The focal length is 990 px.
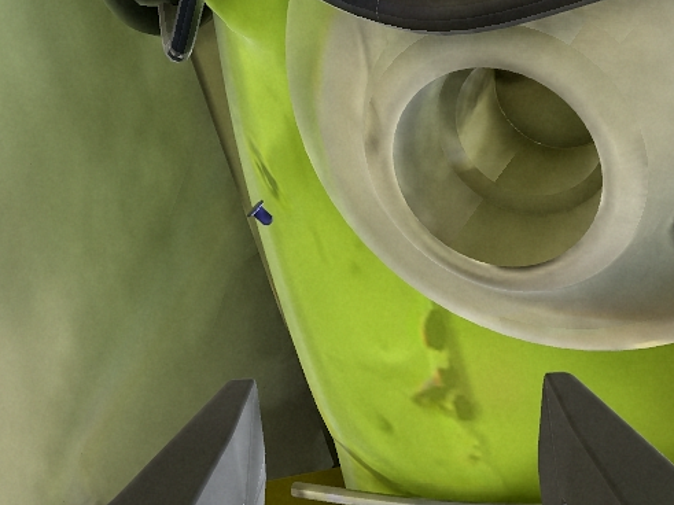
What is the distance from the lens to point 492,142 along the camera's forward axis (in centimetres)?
18.3

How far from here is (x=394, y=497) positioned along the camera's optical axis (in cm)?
27.0

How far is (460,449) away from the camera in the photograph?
0.254m

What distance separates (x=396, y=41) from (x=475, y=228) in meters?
0.036

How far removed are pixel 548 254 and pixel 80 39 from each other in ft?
0.731

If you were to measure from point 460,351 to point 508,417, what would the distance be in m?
0.021

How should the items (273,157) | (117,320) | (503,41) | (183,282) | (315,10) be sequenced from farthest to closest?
(183,282)
(117,320)
(273,157)
(315,10)
(503,41)

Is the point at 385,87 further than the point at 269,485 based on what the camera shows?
No

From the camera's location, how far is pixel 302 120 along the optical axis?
0.649 feet

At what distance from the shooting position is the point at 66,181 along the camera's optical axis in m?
0.327

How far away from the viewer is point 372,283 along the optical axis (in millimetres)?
239

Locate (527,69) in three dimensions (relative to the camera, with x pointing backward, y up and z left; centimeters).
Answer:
(-14.3, 2.6, -2.8)

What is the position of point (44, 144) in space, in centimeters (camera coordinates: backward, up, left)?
(-32.0, 3.5, 9.4)

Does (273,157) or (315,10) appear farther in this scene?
(273,157)

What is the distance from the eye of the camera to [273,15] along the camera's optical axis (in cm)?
21.2

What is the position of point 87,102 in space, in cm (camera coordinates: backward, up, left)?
(-33.6, 5.1, 8.4)

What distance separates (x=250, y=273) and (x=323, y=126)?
229 millimetres

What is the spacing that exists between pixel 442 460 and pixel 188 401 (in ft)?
0.477

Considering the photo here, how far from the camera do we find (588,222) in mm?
159

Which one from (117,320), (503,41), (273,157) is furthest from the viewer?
(117,320)

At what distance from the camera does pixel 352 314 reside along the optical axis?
0.815 ft

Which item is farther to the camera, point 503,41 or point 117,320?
point 117,320

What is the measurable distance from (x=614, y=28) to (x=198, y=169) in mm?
261
